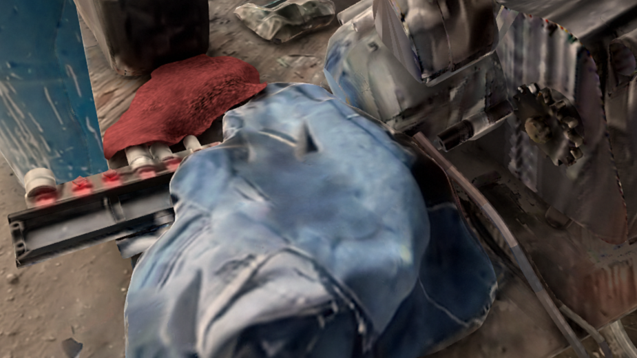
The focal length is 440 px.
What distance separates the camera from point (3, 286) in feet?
3.726

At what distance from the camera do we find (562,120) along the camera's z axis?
0.265 m

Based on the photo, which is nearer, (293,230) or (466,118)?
(293,230)

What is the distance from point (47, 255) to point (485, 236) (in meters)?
0.330

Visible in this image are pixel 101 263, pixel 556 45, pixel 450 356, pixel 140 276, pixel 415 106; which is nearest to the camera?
pixel 556 45

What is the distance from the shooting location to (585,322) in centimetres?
32.0

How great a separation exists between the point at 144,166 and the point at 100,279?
95.5 cm

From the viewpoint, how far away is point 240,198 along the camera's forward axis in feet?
0.926

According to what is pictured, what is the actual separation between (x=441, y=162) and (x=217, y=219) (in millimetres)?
162

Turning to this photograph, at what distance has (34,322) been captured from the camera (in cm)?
108.2

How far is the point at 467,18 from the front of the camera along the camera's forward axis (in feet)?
0.839

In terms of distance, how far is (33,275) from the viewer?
3.818 feet

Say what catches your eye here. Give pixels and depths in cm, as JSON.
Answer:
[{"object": "engine cables", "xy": [566, 330], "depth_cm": 30.9}, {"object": "red rag", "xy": [152, 110], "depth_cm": 40.7}, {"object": "crumpled bag", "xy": [312, 13], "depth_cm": 58.4}]

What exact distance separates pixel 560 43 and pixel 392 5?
0.100m

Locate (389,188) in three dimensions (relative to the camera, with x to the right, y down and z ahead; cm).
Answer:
(4.7, 0.6, 29.3)

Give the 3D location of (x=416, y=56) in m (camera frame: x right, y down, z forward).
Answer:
(0.059, -0.074, 0.264)

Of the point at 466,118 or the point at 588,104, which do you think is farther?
the point at 466,118

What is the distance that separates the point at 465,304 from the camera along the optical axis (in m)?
0.317
